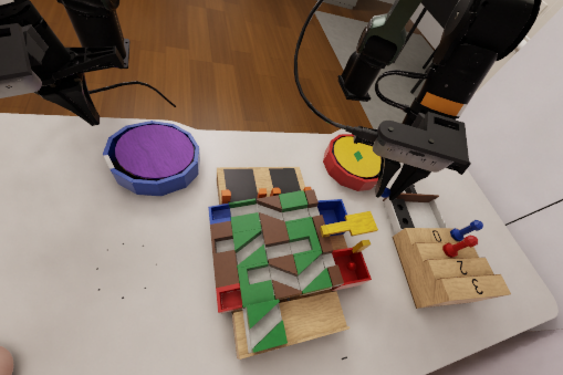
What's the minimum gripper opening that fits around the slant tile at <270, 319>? 5.3 cm
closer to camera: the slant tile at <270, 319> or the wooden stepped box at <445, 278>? the slant tile
